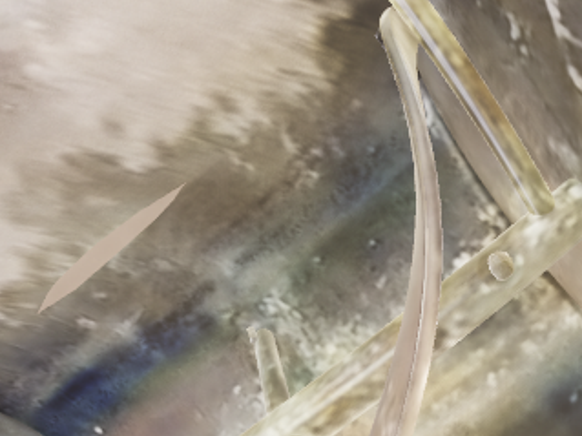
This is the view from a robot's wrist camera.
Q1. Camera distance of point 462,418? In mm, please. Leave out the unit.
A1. 466

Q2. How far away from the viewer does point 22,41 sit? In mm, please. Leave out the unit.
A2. 236

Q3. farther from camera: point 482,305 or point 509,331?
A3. point 509,331

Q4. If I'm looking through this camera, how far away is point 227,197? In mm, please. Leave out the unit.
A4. 446

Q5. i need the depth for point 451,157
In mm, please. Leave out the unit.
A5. 500

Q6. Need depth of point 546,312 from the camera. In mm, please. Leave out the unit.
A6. 479

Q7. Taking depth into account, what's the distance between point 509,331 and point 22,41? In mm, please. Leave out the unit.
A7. 430

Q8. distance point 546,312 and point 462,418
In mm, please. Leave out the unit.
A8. 117

